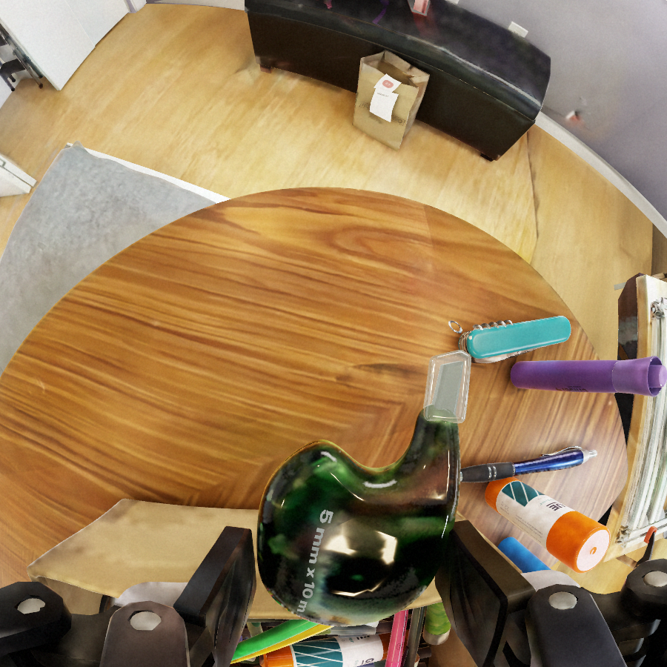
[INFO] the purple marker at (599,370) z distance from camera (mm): 131
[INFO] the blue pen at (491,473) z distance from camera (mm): 199
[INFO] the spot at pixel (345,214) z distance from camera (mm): 220
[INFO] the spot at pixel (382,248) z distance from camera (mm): 219
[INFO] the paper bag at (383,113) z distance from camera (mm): 1047
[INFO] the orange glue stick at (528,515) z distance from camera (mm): 155
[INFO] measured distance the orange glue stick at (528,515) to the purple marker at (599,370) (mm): 91
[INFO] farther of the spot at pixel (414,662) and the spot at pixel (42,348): spot at pixel (42,348)
